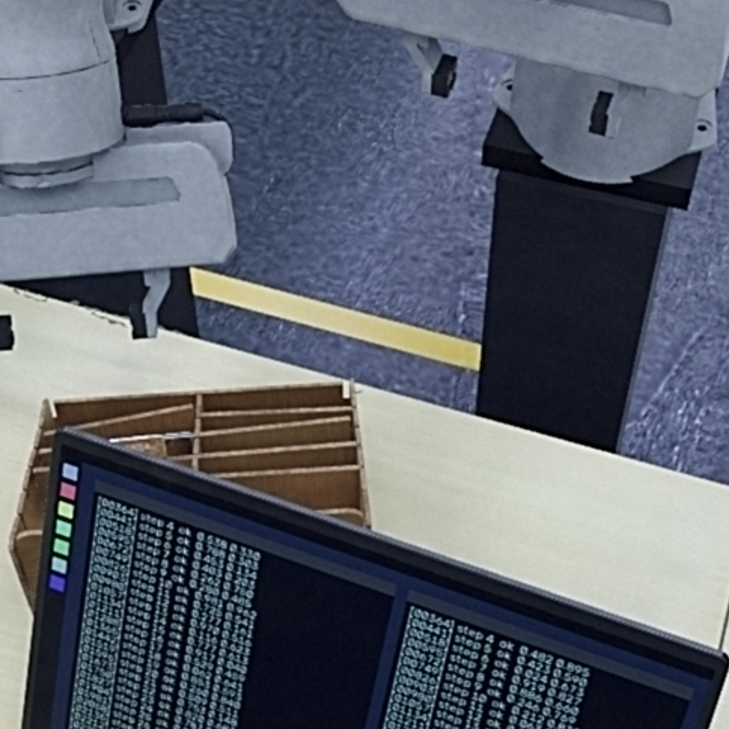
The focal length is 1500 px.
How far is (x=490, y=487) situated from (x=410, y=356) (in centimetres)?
101.9

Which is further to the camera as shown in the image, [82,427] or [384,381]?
[384,381]

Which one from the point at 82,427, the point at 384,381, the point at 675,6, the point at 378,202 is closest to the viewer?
the point at 675,6

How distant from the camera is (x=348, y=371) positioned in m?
2.02

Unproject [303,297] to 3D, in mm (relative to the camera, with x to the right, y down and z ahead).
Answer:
(-85, -94, 2104)

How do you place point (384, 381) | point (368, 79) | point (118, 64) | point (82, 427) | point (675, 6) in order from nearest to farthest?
point (675, 6) < point (82, 427) < point (118, 64) < point (384, 381) < point (368, 79)

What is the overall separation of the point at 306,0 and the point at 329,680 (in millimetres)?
1907

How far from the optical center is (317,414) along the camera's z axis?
0.97 meters

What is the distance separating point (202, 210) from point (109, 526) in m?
0.18

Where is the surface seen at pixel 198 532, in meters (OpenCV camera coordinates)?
(-0.086, 0.086, 0.777)

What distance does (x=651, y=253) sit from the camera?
1.22 metres

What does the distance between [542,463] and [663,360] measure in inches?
40.86

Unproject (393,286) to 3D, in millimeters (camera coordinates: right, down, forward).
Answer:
(41, -109, 2116)

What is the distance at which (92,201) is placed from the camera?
84.0 centimetres

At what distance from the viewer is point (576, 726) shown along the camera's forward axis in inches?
29.14

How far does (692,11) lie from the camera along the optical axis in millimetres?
703

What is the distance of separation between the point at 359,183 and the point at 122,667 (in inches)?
58.77

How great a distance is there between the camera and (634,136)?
1159 mm

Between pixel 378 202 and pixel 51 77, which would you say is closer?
pixel 51 77

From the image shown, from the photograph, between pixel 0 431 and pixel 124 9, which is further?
pixel 124 9

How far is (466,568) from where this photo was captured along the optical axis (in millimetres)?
731

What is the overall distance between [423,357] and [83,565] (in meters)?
1.25

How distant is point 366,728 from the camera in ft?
2.57
